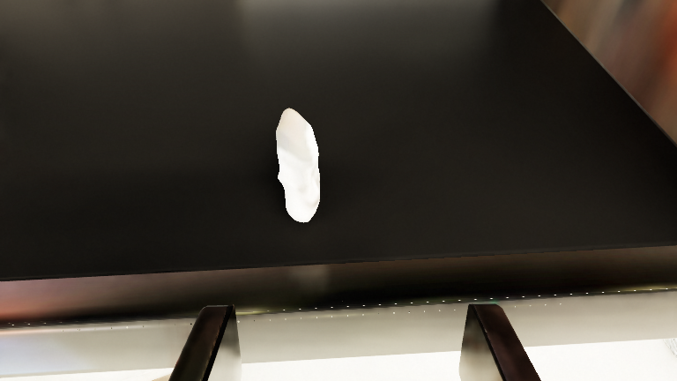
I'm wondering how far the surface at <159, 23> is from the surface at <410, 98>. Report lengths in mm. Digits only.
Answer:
218
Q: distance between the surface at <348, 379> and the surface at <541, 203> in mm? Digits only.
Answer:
679
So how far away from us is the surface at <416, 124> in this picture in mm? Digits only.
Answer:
250
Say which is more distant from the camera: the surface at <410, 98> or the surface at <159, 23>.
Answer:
surface at <159, 23>
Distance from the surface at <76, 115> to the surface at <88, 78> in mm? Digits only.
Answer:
43
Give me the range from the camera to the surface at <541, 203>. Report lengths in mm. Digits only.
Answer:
207
